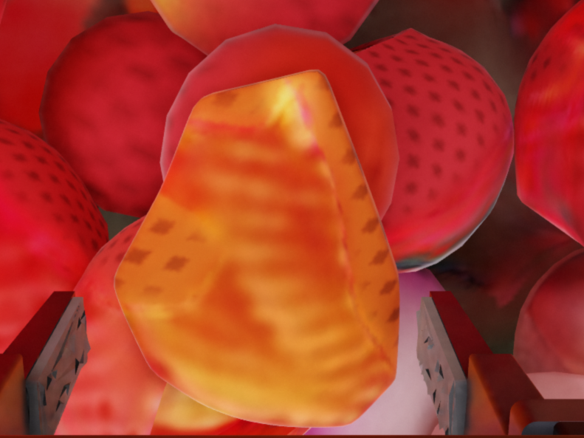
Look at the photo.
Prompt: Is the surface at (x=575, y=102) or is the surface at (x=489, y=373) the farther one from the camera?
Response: the surface at (x=575, y=102)

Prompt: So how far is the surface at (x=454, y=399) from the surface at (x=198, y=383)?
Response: 6.5 centimeters

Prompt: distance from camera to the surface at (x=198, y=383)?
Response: 19.8 centimeters

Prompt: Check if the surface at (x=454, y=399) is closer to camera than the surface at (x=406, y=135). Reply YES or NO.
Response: YES

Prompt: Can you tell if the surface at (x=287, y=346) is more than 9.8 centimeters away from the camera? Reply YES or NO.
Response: YES

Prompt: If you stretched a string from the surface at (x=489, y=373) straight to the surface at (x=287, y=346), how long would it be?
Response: 5.3 centimeters

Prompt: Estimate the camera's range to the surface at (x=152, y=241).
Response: 18.7 centimeters

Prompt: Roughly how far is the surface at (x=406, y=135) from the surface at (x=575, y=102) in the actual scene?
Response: 4.3 centimeters

